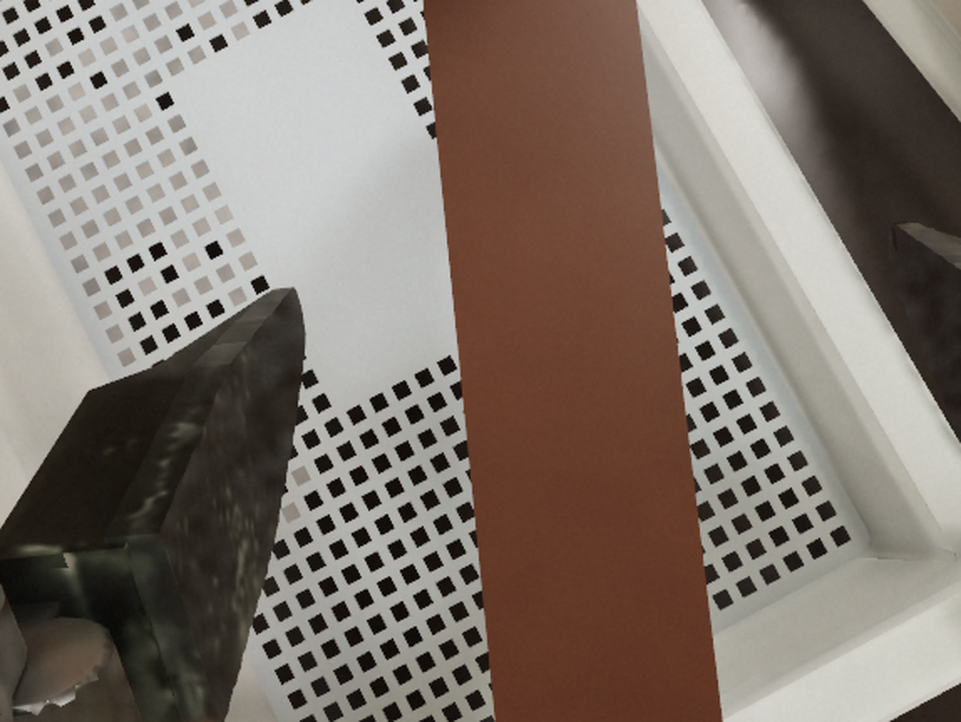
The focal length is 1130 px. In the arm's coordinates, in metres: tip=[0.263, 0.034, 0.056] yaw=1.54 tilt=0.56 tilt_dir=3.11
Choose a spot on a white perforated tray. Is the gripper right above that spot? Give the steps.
White perforated tray: at (295, 131)
Where the gripper would land: (578, 357)
Error right in the picture: about -0.102 m
Error up in the picture: about 0.113 m
Picture right, in the arm's axes = (cos(yaw), sin(yaw)) = (cos(1.54), sin(1.54)) = (0.031, 1.000)
Picture up, in the arm's axes = (-sin(yaw), cos(yaw)) = (-1.000, 0.031)
Move = error right * picture right + error up * picture up = -0.102 * (0.031, 1.000) + 0.113 * (-1.000, 0.031) = (-0.116, -0.098) m
Goal = tip + move = (0.263, 0.034) + (-0.116, -0.098) = (0.147, -0.064) m
Length of the move = sqrt((-0.116)^2 + (-0.098)^2) = 0.152 m
Lined up (within 0.02 m)? 0.152 >= 0.02, so no
